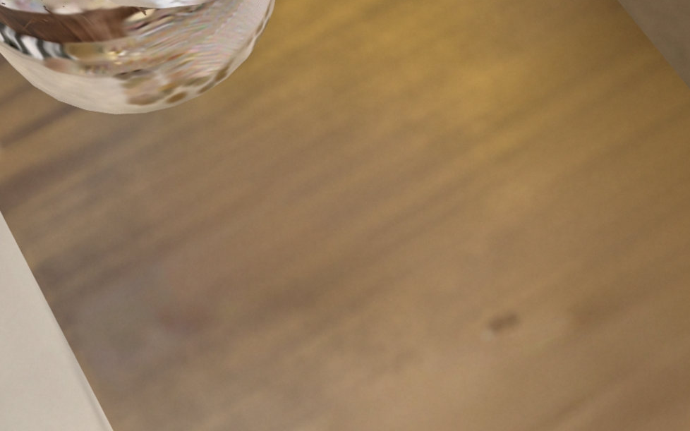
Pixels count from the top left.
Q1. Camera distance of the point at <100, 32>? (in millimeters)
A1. 194 millimetres from the camera.

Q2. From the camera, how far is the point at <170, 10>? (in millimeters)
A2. The depth is 196 millimetres.

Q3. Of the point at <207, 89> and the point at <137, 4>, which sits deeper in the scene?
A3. The point at <207, 89> sits farther back.

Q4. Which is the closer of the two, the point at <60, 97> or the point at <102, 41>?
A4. The point at <102, 41> is nearer.

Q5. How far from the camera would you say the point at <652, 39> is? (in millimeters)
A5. I'd estimate 240 millimetres.

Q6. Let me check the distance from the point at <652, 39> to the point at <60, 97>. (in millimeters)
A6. Close to 173 millimetres.

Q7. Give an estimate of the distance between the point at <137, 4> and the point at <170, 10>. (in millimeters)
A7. It's about 18 millimetres.

